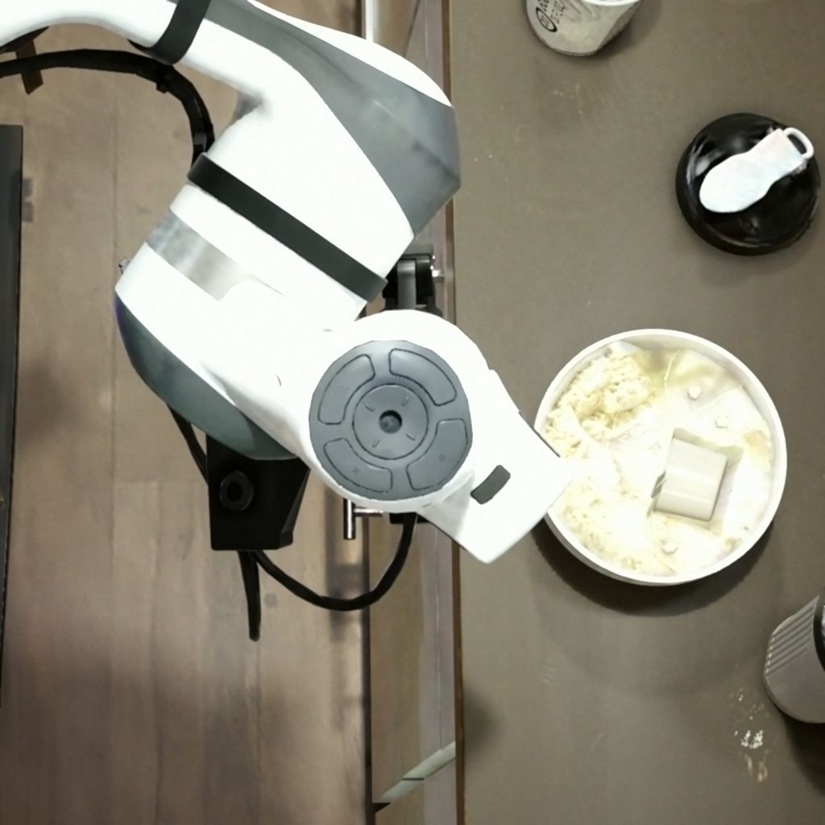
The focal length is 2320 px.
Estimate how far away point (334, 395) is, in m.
0.96
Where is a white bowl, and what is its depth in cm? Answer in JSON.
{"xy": [759, 402], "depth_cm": 149.3}
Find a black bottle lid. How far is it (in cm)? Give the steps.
Pixel: (765, 195)
Opposite edges: (683, 151), (812, 216)
Size in pixels = sqrt((812 - 683)**2 + (216 - 151)**2) = 144 px
Real size ~ 9.8 cm
Depth = focal length * real size / size in pixels = 2320 * 9.8 / 144 = 157.9 cm
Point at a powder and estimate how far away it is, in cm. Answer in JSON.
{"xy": [724, 541], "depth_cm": 147.8}
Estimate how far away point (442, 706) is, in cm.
167.5
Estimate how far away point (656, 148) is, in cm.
158.8
